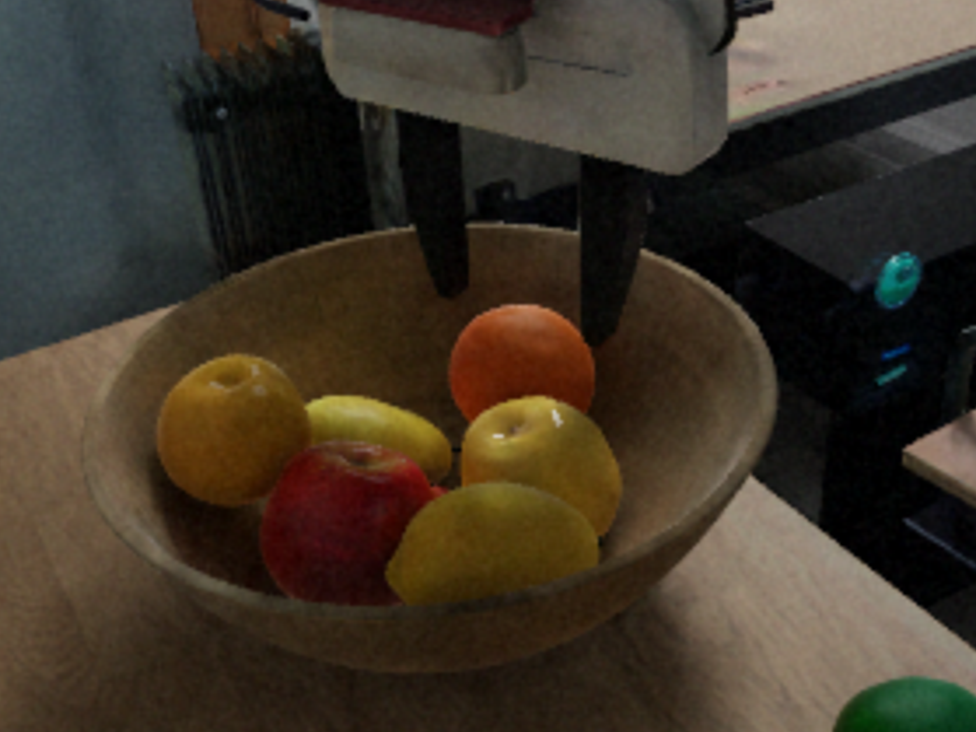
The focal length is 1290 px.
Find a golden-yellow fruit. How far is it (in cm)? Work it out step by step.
Pixel: (250, 446)
Opposite edges: (178, 484), (286, 377)
Size in the image = sqrt((286 - 178)^2 + (484 - 377)^2) = 152 px
Physical size: about 7.1 cm
Depth = focal length * physical size / size in the image = 1290 * 7.1 / 152 = 60.3 cm
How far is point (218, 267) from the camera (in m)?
2.162
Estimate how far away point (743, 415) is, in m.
0.578
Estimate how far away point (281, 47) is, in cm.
212.7
